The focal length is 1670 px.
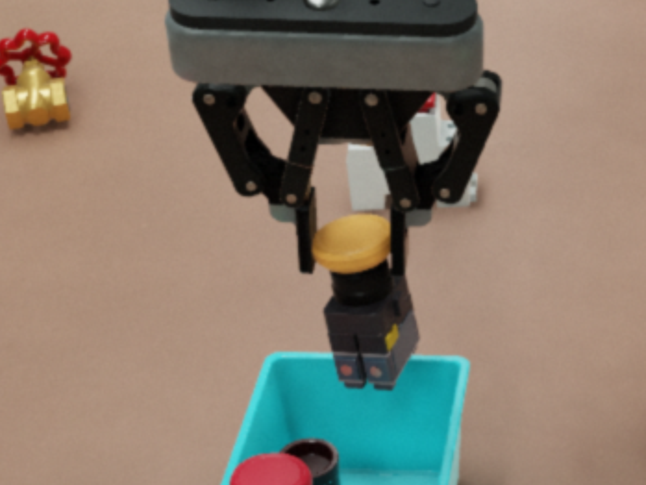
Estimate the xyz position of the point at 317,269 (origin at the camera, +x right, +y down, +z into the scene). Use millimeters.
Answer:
(-3, 17, 1093)

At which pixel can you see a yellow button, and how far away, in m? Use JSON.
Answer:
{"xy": [356, 326], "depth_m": 0.797}

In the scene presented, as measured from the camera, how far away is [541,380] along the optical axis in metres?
0.97

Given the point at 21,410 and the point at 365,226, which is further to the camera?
the point at 21,410

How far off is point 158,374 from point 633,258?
1.017ft

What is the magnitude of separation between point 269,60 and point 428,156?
1.582 ft

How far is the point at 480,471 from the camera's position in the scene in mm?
911

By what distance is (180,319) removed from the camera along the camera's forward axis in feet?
3.48

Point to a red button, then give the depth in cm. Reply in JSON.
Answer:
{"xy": [263, 482], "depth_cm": 78.7}

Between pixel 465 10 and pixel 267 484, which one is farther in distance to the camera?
pixel 267 484

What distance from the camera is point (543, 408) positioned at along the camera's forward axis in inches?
37.39

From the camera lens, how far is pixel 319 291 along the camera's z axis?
107.2 cm

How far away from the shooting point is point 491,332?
101.6 centimetres

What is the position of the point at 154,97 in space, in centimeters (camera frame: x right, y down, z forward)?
(-13.1, -11.4, 132.0)

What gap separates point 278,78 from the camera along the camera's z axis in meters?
0.65

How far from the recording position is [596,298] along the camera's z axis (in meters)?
1.03

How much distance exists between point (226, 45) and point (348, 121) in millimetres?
118

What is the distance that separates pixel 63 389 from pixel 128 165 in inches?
10.32
